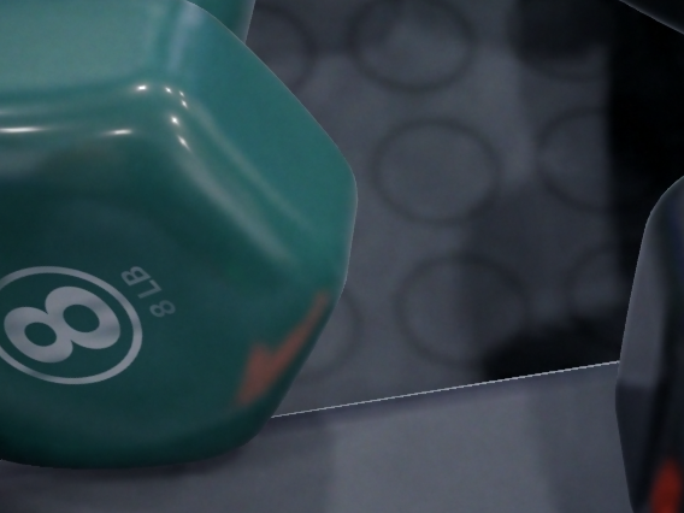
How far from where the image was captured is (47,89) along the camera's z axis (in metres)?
0.434

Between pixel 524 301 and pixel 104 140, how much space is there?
154 millimetres

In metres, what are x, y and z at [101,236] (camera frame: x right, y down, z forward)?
(-0.037, -0.003, 0.440)

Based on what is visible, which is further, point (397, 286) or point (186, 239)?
point (397, 286)

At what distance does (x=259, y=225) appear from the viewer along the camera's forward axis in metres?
0.441

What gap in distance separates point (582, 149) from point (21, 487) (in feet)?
0.515

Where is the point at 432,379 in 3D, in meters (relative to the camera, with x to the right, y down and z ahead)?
(0.018, 0.024, 0.553)

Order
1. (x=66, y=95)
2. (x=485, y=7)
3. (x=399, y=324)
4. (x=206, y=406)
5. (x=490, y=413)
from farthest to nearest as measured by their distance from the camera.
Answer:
(x=485, y=7) > (x=399, y=324) > (x=490, y=413) > (x=206, y=406) > (x=66, y=95)

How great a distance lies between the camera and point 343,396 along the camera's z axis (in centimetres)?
54.9

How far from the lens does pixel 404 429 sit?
50.0 cm

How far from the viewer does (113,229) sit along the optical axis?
1.439ft

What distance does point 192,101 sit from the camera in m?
0.435

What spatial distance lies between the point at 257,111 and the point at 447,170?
13.7 cm

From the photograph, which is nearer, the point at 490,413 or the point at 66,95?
the point at 66,95

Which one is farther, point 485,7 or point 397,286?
point 485,7

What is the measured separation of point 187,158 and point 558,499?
0.104 metres

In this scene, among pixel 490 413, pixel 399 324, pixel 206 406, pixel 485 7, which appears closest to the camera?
pixel 206 406

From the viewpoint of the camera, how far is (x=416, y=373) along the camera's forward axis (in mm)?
553

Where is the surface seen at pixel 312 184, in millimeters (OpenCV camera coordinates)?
(-5, -11, 454)

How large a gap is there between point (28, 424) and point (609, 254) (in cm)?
15.0

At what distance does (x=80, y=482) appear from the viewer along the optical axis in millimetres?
489

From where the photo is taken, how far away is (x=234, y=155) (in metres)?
0.438

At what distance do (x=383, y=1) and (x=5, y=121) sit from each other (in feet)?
0.611
